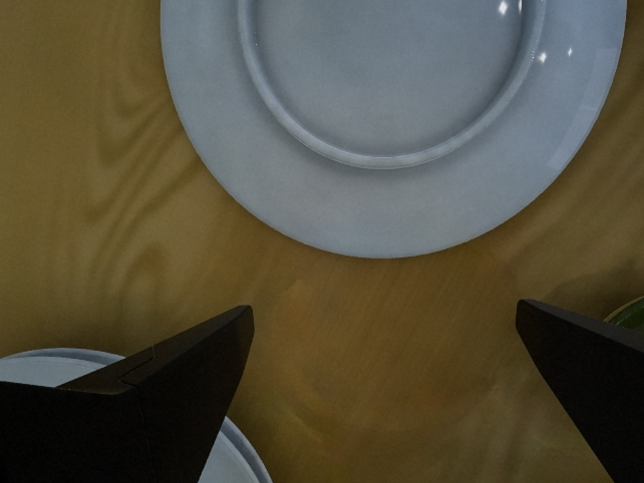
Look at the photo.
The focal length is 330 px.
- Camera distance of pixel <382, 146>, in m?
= 0.138
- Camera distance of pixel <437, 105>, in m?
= 0.132
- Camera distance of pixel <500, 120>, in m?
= 0.132
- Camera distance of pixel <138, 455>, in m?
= 0.062
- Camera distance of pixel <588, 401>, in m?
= 0.076
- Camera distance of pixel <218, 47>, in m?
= 0.142
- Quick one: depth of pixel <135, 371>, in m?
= 0.067
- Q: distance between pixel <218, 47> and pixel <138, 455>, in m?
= 0.145
